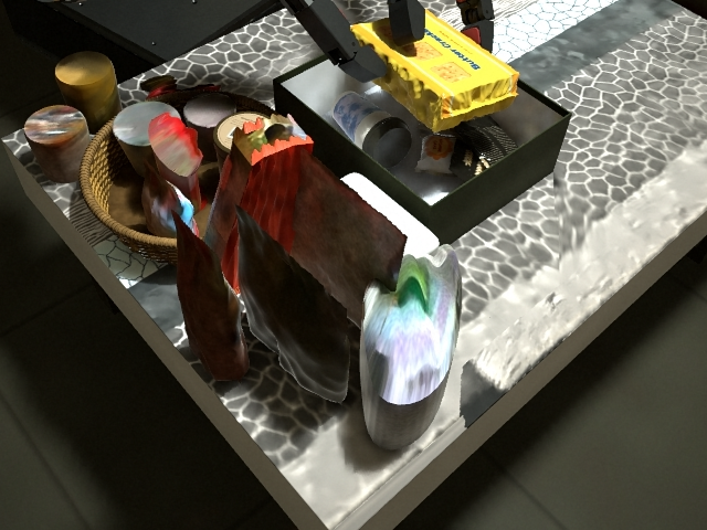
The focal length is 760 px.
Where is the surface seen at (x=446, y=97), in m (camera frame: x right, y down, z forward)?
(0.122, -0.219, 0.989)

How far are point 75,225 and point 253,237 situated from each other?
0.375 m

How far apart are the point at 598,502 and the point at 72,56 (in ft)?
3.714

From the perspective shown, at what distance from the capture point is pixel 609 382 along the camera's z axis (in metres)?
1.445

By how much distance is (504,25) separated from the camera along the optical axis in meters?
1.420

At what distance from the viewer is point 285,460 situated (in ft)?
2.877

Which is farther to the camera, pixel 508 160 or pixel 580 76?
pixel 580 76

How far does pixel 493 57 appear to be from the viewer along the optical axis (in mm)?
1075

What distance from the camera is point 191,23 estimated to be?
142.5cm

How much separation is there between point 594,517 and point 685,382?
34.7 centimetres

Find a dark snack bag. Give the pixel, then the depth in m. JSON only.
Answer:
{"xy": [297, 334], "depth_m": 0.835}

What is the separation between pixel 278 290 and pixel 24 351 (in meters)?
0.835

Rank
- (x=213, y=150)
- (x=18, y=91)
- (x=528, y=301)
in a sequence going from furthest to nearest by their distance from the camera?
1. (x=18, y=91)
2. (x=213, y=150)
3. (x=528, y=301)

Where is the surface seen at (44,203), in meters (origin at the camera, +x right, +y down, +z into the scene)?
(-0.487, -0.097, 1.191)

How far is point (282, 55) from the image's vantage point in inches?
53.02

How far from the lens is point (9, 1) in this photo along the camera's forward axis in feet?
5.173

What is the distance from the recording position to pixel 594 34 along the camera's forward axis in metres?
1.410

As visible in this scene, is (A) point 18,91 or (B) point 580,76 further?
(A) point 18,91

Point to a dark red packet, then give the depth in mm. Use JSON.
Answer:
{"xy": [196, 282], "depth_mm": 808}

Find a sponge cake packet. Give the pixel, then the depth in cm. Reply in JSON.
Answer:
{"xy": [430, 154], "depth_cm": 114.1}

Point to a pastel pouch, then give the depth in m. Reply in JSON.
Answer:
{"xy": [419, 363], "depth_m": 0.828}

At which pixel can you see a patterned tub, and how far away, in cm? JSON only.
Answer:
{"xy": [52, 129], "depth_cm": 109.2}
